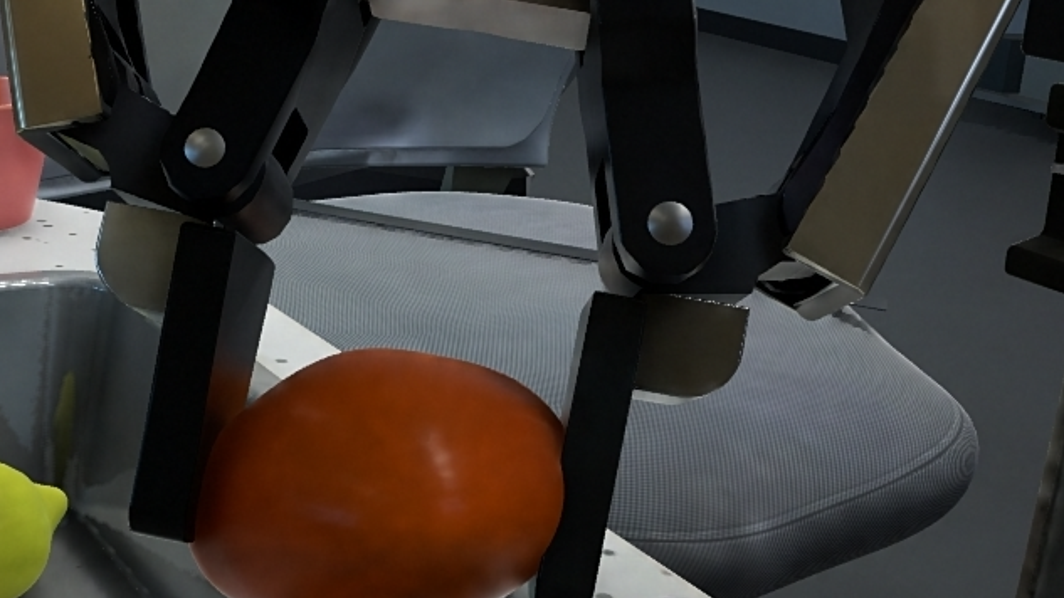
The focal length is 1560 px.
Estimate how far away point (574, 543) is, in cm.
17.4
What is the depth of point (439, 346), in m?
0.746
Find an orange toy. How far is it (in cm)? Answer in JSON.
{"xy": [340, 476], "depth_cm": 16.4}
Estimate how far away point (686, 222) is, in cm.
17.4
